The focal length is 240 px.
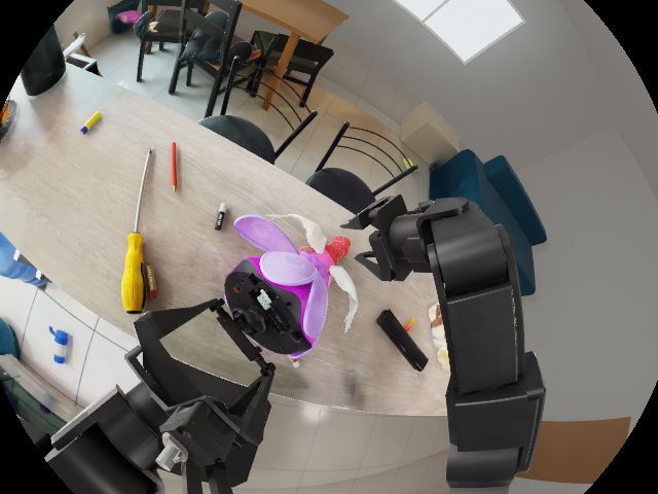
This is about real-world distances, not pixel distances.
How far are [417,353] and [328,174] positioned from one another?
2.234 feet

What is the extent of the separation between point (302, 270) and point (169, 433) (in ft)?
0.691

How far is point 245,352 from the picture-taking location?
0.227 m

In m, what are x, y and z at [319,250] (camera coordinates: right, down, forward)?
(-0.015, 0.005, 0.367)

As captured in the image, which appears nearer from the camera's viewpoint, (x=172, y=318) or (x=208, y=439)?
(x=208, y=439)

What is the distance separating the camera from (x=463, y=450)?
170 mm

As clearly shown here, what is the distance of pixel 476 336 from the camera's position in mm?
177

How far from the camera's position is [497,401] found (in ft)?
0.505

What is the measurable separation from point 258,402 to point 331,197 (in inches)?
29.75

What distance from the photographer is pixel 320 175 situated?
868 mm

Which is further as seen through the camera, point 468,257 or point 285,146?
point 285,146

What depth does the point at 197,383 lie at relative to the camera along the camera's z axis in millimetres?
857

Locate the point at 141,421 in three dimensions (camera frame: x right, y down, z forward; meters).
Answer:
(-0.117, 0.109, 0.092)

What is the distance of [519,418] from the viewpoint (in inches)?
5.48

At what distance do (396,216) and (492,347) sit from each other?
0.196 meters

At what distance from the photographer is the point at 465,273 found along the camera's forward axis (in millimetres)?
181

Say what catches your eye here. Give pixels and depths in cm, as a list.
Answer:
- bar stool [226, 124]: 71.7 cm
- purple fairy toy [301, 296]: 24.0 cm
- dining chair [211, 53]: 97.4 cm
- black plastic component [238, 334]: 21.7 cm

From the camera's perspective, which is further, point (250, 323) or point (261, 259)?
point (250, 323)
